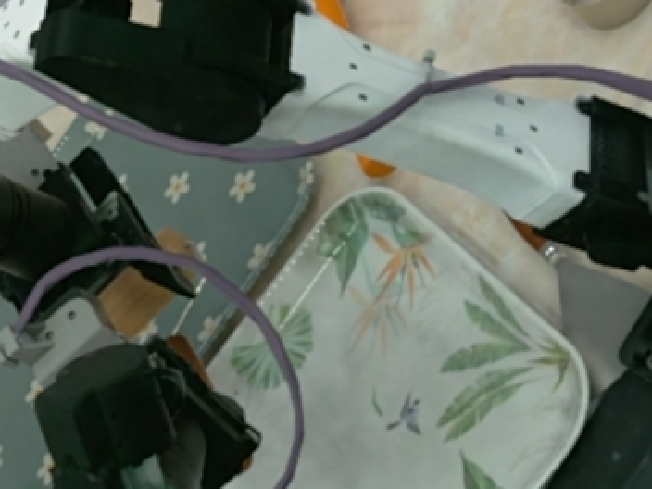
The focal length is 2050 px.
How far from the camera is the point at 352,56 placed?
1.12m

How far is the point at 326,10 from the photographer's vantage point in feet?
5.24

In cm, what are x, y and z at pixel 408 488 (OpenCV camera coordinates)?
(5.6, 16.5, 139.5)

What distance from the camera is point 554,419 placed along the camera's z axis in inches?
52.70

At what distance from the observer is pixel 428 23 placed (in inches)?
61.63

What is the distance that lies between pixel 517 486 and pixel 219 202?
40.9 cm

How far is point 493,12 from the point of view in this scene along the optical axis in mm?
1525

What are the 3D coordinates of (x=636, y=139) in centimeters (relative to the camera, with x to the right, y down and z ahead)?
(18.0, -6.1, 119.7)

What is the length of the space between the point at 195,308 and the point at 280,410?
14.2 cm

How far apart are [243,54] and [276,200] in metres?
0.51

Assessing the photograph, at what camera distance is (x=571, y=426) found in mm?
1312

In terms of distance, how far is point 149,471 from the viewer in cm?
119.7

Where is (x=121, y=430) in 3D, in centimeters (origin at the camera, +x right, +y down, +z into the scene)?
(-11.9, 10.8, 118.6)

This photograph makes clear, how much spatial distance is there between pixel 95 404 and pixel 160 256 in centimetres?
11.8

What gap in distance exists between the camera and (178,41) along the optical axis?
107.0 cm

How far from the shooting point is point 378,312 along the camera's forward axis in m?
1.48
